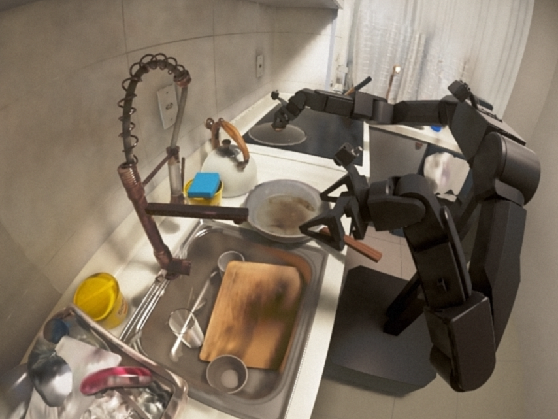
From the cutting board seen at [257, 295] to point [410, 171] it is 1.404 meters.
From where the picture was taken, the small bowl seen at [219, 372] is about 0.523 meters away.
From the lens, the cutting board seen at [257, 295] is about 0.630 meters away.
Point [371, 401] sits 0.973 meters from the camera.
